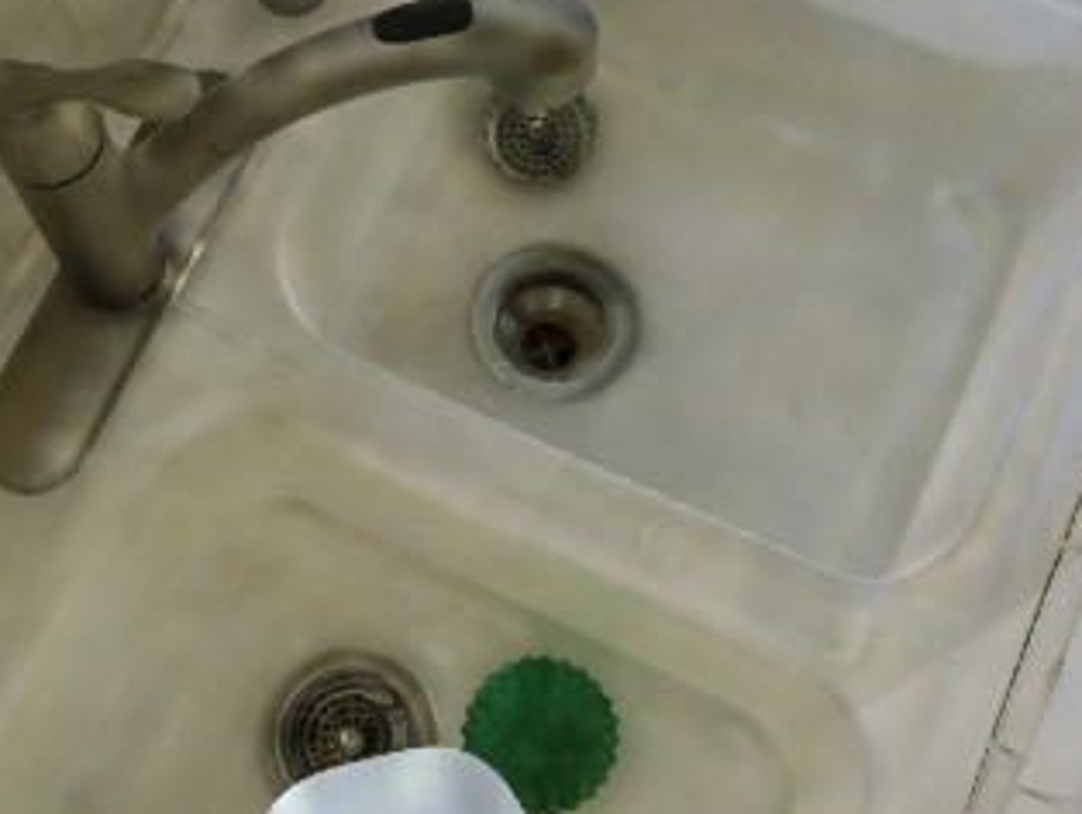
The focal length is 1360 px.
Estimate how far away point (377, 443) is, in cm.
74.9
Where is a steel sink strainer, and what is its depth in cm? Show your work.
Location: (542, 143)
Edges: (479, 141), (599, 136)
Span in the image = √((599 − 479)² + (141 − 136)²) = 120 px
Actual span ≈ 8.5 cm
Distance = focal length × actual span / span in the image = 1360 × 8.5 / 120 = 96.3 cm
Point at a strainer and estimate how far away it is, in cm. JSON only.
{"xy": [342, 739], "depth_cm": 89.1}
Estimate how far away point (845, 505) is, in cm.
90.3
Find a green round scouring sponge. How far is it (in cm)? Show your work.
Location: (570, 729)
Edges: (489, 674), (601, 786)
Span in the image = √((601 − 489)² + (786 − 674)²) = 158 px
Actual span ≈ 9.4 cm
Distance = focal length × actual span / span in the image = 1360 × 9.4 / 158 = 80.9 cm
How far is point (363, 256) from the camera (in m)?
0.94
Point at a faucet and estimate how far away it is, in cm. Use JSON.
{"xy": [384, 50], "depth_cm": 55.5}
